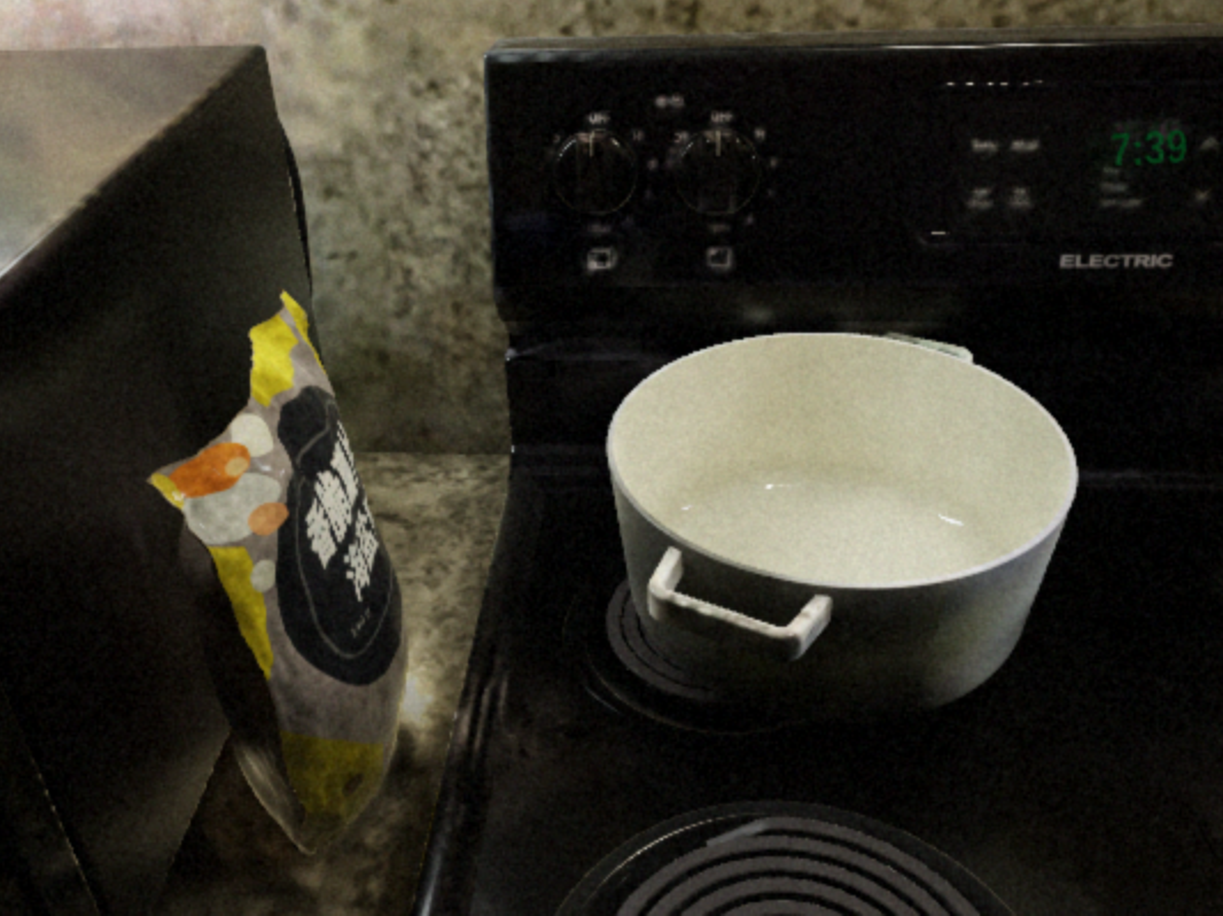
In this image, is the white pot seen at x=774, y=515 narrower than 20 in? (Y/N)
Y
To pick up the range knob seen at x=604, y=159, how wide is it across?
About 2.0 in
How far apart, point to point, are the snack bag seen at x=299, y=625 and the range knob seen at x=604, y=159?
About 12.7 in
